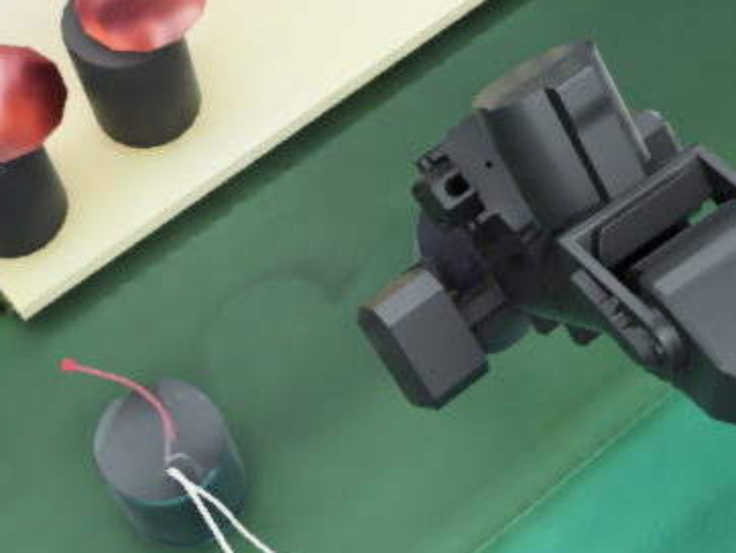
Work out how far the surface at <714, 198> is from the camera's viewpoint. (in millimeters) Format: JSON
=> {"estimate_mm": 630}
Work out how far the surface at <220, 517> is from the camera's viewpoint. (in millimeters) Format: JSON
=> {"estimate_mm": 917}
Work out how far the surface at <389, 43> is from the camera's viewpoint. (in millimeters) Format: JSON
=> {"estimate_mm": 1054}
